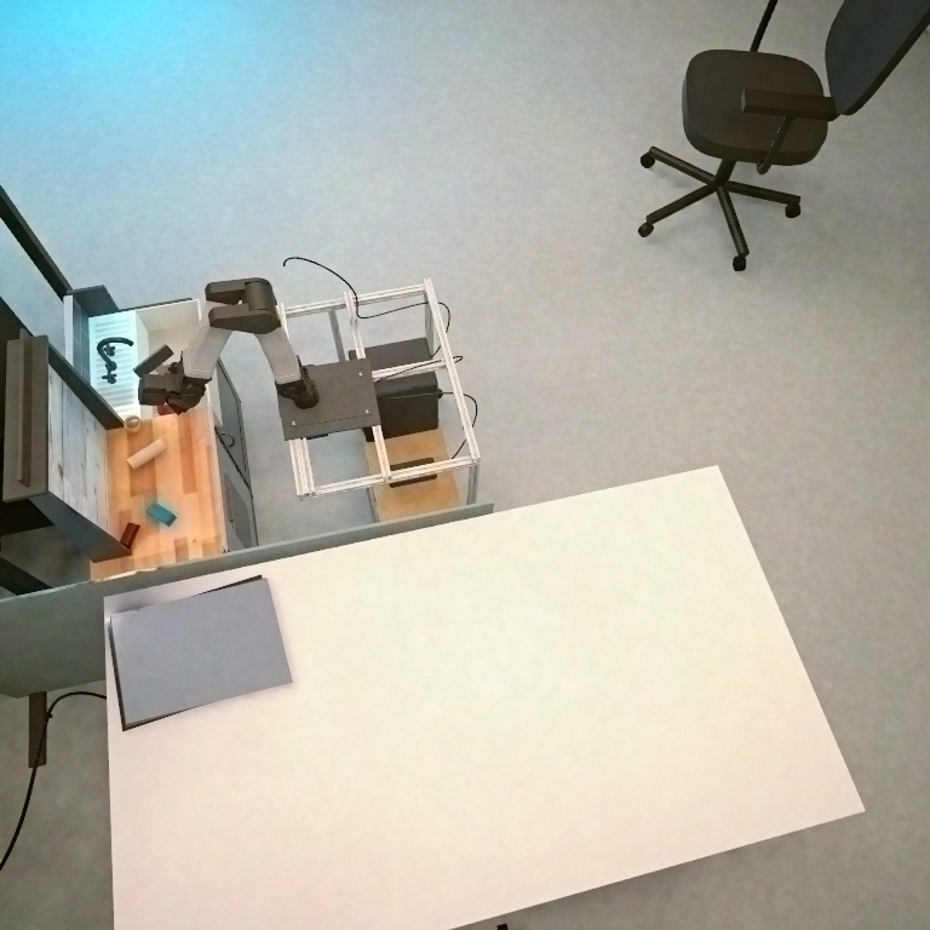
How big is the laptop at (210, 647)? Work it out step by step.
True span ≈ 30.9 cm
Endpoints: (113, 674), (279, 629)
Span in pixels = √((279 - 113)² + (674 - 629)²) = 172 px
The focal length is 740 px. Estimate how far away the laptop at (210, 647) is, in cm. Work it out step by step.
Depth = focal length · true span / span in pixels = 740 · 30.9 / 172 = 132.9 cm
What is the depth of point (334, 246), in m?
2.76
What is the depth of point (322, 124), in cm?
303.7
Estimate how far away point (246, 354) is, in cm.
254.2
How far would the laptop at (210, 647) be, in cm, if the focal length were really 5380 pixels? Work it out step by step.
Depth = focal length · true span / span in pixels = 5380 · 30.9 / 172 = 966.5 cm
